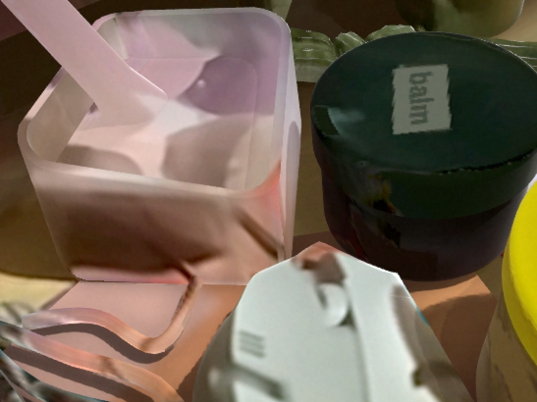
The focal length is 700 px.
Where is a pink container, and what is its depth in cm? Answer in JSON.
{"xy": [198, 194], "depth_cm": 22.7}
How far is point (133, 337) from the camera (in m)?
0.234
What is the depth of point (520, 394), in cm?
18.9
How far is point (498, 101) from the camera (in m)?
0.233
